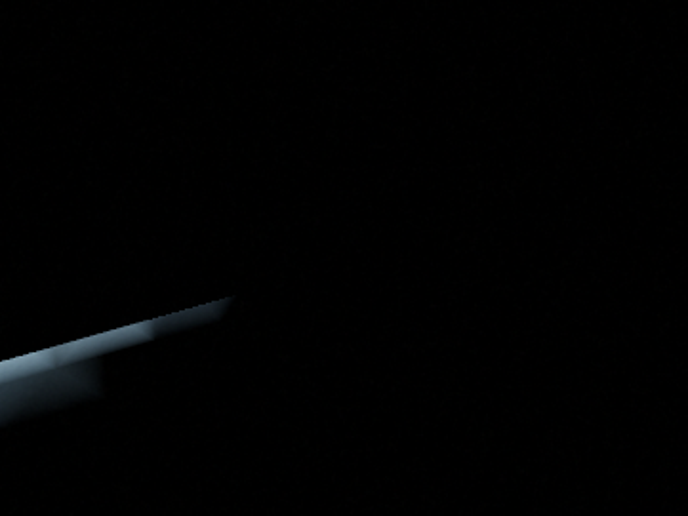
Q: please estimate depth for pixel column 568, row 389
A: Around 201 centimetres.
Q: please estimate depth for pixel column 258, row 398
A: Around 184 centimetres.
Q: please estimate depth for pixel column 366, row 10
A: Around 156 centimetres.
